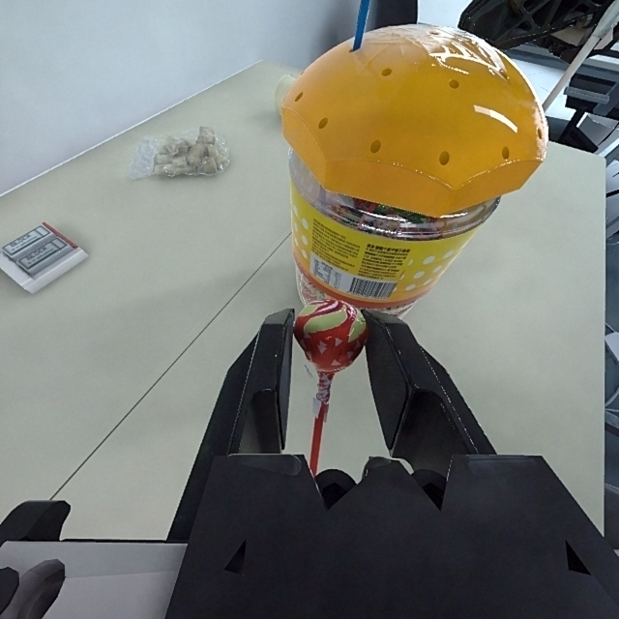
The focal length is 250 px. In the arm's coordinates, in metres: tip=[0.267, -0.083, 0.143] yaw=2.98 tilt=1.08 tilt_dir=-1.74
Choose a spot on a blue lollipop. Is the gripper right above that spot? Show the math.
Blue lollipop: pixel (357, 38)
Spot straight below the gripper: (311, 392)
Error right in the image ≈ 0.012 m
Error up in the image ≈ 0.123 m
Image right, in the arm's axes = (cos(yaw), sin(yaw)) = (cos(2.98), sin(2.98)) = (-0.987, 0.161)
Image up, in the arm's axes = (-sin(yaw), cos(yaw)) = (-0.161, -0.987)
Move = error right × image right + error up × image up = 0.012 × (-0.987, 0.161) + 0.123 × (-0.161, -0.987) = (-0.032, -0.119) m
Target = tip + move = (0.267, -0.083) + (-0.032, -0.119) = (0.235, -0.202) m
Distance to move = √((-0.032)² + (-0.119)²) = 0.123 m
Lined up (within 0.02 m)? 0.123 ≥ 0.02, so no
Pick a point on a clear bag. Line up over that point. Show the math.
Clear bag: pixel (196, 142)
Spot straight below the gripper: (311, 392)
Error right in the image ≈ -0.185 m
Error up in the image ≈ 0.372 m
Image right, in the arm's axes = (cos(yaw), sin(yaw)) = (cos(2.98), sin(2.98)) = (-0.987, 0.161)
Image up, in the arm's axes = (-sin(yaw), cos(yaw)) = (-0.161, -0.987)
Move = error right × image right + error up × image up = -0.185 × (-0.987, 0.161) + 0.372 × (-0.161, -0.987) = (0.123, -0.397) m
Target = tip + move = (0.267, -0.083) + (0.123, -0.397) = (0.390, -0.480) m
Distance to move = √(0.123² + (-0.397)²) = 0.416 m
Lined up before the move (within 0.02 m)? 0.416 ≥ 0.02, so no
